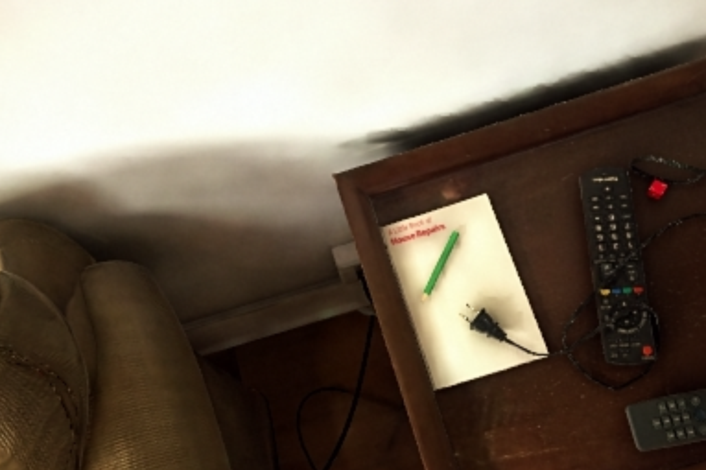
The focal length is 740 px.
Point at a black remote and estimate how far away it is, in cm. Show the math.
Location: (603, 246)
Edge pixels: (603, 165), (616, 266)
Size in pixels = √((616 − 603)² + (266 − 165)²) = 102 px
Real size ≈ 11.1 cm
Depth = focal length × real size / size in pixels = 740 × 11.1 / 102 = 80.5 cm
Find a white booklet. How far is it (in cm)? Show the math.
Location: (467, 273)
Edge pixels: (437, 210), (491, 373)
Size in pixels = √((491 − 437)² + (373 − 210)²) = 172 px
Real size ≈ 18.6 cm
Depth = focal length × real size / size in pixels = 740 × 18.6 / 172 = 80.0 cm
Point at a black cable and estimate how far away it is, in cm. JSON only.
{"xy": [487, 325], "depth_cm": 76.0}
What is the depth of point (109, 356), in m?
0.784
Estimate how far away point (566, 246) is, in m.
0.801
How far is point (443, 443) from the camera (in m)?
0.734
